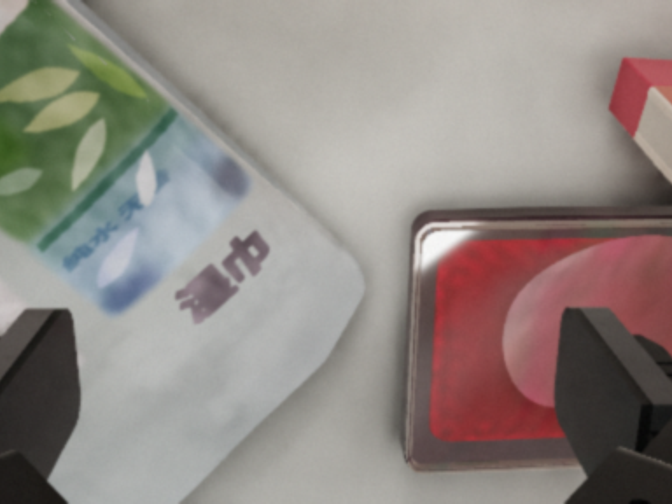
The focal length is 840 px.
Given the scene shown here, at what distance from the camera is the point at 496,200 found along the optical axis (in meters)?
0.250

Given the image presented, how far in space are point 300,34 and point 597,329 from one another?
130 mm

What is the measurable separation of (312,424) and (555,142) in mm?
115

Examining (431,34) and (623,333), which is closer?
(623,333)

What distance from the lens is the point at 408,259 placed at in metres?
0.253

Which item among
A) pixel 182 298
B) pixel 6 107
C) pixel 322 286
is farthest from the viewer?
pixel 322 286

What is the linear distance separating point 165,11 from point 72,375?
116 millimetres

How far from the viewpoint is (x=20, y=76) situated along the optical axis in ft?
0.626

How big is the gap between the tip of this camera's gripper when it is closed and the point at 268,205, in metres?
0.072

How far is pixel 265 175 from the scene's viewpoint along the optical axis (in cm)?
23.5

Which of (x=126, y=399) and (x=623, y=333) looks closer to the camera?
(x=623, y=333)

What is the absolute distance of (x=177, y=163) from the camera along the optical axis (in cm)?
20.3

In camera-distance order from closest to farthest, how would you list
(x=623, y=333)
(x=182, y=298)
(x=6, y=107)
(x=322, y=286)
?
(x=623, y=333) → (x=6, y=107) → (x=182, y=298) → (x=322, y=286)

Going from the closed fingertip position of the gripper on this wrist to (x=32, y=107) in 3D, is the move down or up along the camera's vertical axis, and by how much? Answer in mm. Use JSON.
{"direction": "up", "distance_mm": 50}

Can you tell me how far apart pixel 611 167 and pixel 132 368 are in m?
0.150

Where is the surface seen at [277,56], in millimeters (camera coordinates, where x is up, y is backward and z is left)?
(53, -230, 16)

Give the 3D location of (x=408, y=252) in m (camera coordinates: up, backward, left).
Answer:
(0.000, -0.252, -0.022)

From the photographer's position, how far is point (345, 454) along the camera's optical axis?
0.273m

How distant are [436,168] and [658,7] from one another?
0.249 ft

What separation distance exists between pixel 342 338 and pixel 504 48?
0.098m

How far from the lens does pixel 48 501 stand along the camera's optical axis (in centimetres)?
8.0

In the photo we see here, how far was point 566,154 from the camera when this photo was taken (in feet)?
0.811

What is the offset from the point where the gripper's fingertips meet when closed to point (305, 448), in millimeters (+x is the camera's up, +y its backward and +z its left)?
(-47, -116, 7)

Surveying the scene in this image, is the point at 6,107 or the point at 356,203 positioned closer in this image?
the point at 6,107

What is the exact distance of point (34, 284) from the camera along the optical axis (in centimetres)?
21.1

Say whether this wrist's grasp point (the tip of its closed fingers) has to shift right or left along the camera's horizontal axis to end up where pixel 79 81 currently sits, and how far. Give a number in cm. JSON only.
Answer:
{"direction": "left", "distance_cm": 5.6}

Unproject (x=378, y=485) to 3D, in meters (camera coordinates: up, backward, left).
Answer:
(-0.077, -0.278, -0.014)
